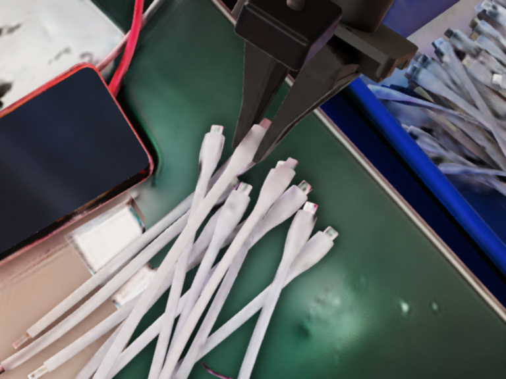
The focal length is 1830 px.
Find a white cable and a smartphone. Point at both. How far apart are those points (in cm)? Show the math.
White cable: pixel (230, 213), depth ≈ 107.1 cm
Smartphone: pixel (80, 160), depth ≈ 107.9 cm
Gap across the image ≈ 9.4 cm
Depth gap = 107.9 − 107.1 = 0.8 cm
Total distance = √(gap across the image² + depth gap²) = √(9.4² + 0.8²) = 9.4 cm
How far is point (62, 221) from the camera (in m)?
1.070
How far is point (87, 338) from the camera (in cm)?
105.5
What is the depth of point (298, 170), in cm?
110.0
